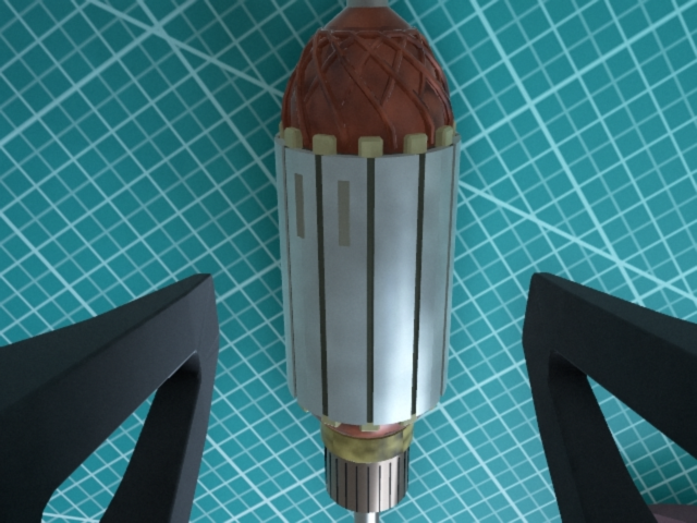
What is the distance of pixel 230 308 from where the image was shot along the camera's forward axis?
0.467 feet

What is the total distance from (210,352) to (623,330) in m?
0.064

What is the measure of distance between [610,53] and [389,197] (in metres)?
0.056

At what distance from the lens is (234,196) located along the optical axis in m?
0.132

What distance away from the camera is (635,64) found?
0.123m

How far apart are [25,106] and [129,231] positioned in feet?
0.099

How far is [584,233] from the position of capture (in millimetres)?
136

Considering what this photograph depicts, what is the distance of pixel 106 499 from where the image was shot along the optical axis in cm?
16.2

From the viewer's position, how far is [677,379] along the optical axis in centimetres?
6.5

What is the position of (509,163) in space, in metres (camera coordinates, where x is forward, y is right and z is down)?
(0.130, 0.032, -0.019)

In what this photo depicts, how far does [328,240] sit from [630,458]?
0.103 m

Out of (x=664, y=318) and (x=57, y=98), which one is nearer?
(x=664, y=318)

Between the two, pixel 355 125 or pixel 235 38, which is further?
pixel 235 38

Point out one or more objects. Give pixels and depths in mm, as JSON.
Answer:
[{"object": "silver armature", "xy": [371, 154], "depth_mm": 99}]

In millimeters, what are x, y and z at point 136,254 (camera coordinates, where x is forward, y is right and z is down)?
(137, -44, -1)

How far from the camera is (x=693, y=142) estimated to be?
12.9 centimetres

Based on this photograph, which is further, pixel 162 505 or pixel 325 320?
pixel 325 320

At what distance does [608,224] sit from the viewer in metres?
0.135
